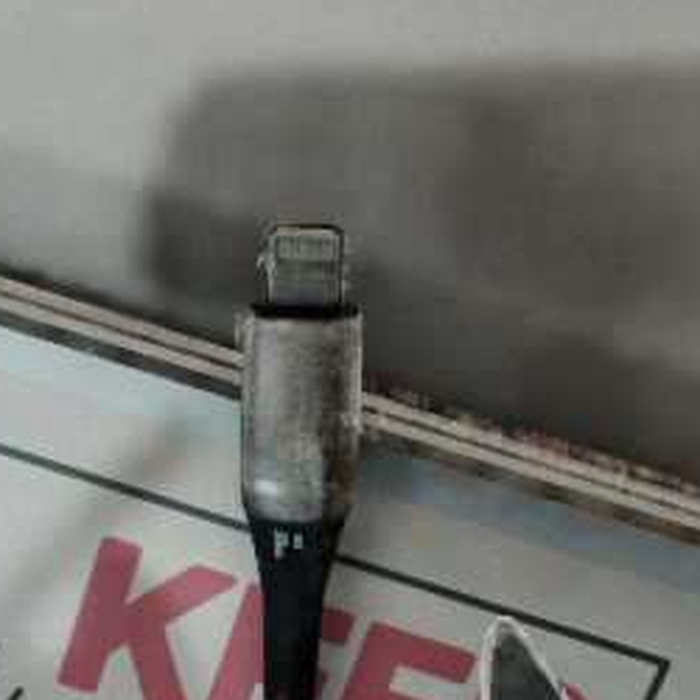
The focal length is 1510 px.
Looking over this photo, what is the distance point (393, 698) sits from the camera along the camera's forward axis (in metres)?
0.146

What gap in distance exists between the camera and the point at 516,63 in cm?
14.8

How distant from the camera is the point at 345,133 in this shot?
151 mm

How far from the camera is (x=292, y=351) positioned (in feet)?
0.425

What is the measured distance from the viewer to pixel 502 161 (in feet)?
0.495

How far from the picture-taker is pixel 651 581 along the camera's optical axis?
0.466 feet

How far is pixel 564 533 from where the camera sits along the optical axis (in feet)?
0.461

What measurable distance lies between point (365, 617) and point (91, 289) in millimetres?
45

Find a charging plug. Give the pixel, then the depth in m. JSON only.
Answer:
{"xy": [303, 270], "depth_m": 0.130}

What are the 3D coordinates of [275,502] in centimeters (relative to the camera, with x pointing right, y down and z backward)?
(-0.7, 1.4, -13.4)

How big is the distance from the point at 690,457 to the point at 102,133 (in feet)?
0.230

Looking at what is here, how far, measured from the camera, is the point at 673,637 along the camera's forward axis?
143mm

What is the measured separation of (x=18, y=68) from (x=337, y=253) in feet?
0.140

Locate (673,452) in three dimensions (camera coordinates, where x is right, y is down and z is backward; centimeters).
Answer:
(3.4, 1.1, -16.1)
